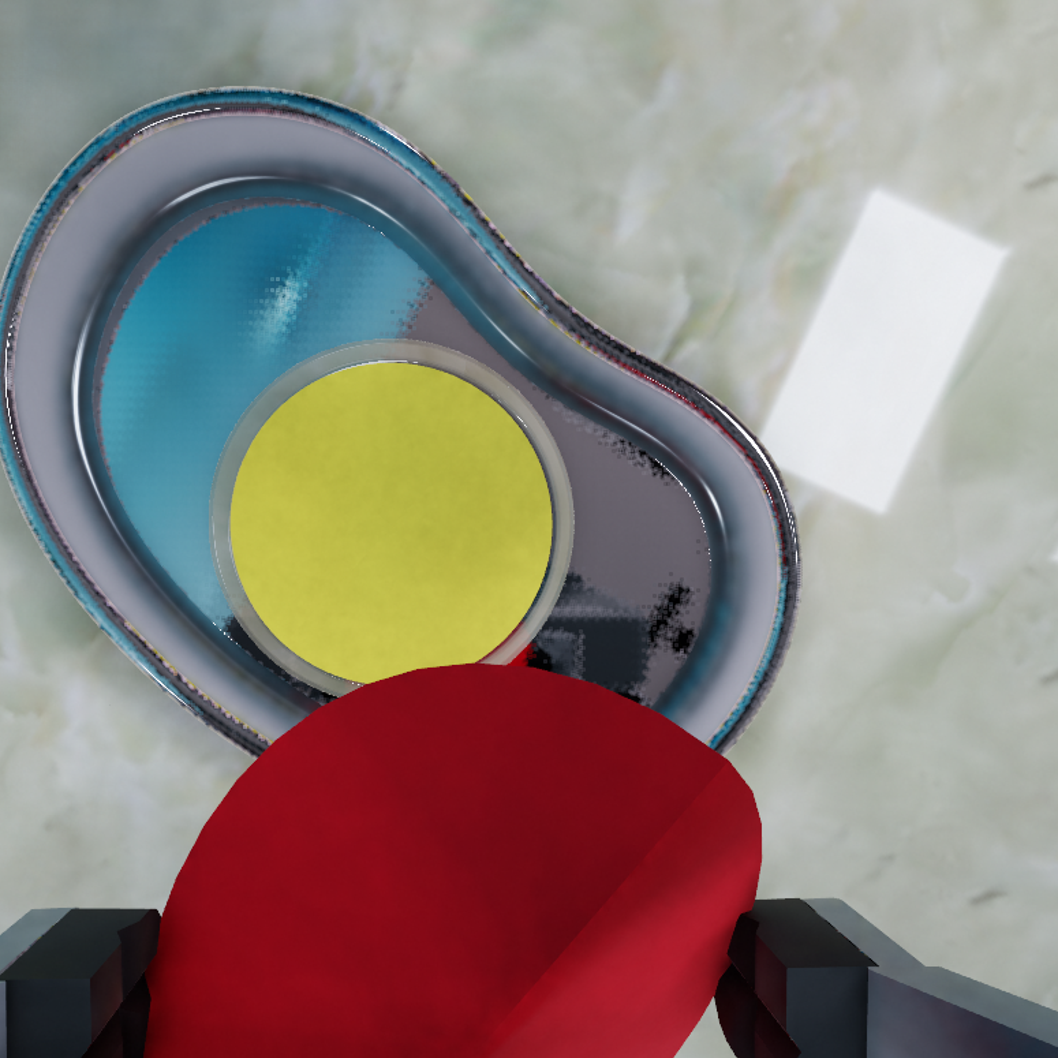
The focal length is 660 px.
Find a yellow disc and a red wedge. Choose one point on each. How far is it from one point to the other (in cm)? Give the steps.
Yellow disc: pixel (362, 539), depth ≈ 16.1 cm
Red wedge: pixel (535, 930), depth ≈ 6.4 cm
Gap in the image plane ≈ 5.4 cm
Depth gap = 16.1 − 6.4 = 9.7 cm
Distance = √(gap in the image plane² + depth gap²) = √(5.4² + 9.7²) = 11.1 cm
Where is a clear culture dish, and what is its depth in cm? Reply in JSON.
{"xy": [268, 406], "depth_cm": 15.3}
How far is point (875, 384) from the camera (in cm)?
16.8
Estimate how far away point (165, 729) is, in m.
0.170
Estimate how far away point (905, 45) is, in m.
0.163
